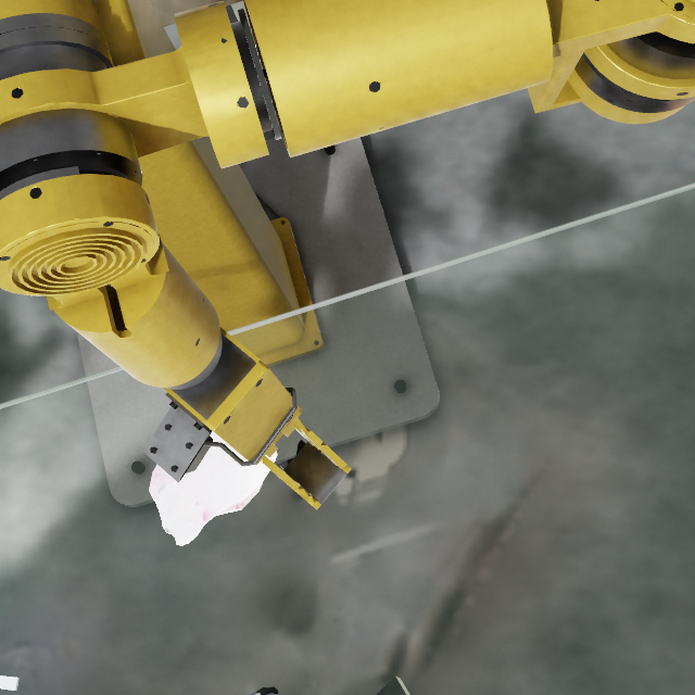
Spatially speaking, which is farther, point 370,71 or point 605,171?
point 605,171

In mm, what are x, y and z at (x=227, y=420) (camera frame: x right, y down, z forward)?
(-57, 35, 600)

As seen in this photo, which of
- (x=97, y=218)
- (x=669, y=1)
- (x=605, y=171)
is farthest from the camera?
(x=605, y=171)

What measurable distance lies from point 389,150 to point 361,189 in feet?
0.280

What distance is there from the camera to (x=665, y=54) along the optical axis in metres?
0.504

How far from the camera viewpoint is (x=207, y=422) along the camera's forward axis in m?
0.595

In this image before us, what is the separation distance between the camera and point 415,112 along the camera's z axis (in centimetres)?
47.2

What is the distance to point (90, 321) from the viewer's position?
49.8 cm

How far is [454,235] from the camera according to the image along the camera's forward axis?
1706 mm

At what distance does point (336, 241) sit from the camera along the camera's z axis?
1696 mm

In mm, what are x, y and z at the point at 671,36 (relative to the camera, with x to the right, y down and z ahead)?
(125, -120, 489)

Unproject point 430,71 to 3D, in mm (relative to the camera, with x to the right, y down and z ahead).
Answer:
(30, -100, 456)

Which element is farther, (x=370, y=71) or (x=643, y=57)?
(x=643, y=57)

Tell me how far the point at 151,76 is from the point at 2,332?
1.378m

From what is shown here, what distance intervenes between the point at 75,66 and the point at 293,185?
127.4 centimetres

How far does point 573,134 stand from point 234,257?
1.947 ft

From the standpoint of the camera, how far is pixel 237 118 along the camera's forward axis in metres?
0.456

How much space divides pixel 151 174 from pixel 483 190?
676 mm

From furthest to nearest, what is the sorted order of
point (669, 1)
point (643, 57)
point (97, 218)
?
point (643, 57) → point (669, 1) → point (97, 218)

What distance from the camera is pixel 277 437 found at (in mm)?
679

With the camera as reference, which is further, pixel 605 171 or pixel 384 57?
pixel 605 171

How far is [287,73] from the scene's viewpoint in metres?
0.449

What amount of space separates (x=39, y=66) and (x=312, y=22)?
0.100 metres
